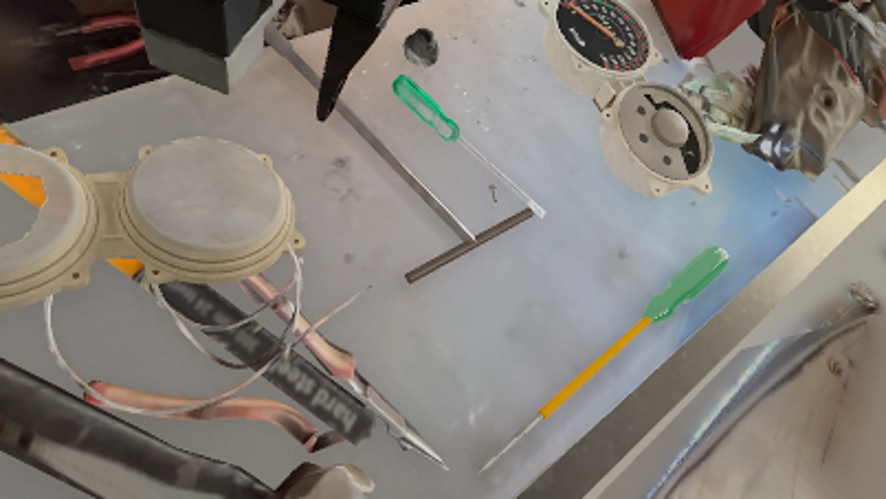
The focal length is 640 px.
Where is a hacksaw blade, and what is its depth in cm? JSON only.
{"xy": [284, 376], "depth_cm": 36.5}
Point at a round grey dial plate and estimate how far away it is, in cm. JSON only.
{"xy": [656, 150], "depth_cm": 49.8}
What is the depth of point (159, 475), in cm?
29.8
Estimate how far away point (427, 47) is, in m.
0.486
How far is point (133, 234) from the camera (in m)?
0.348
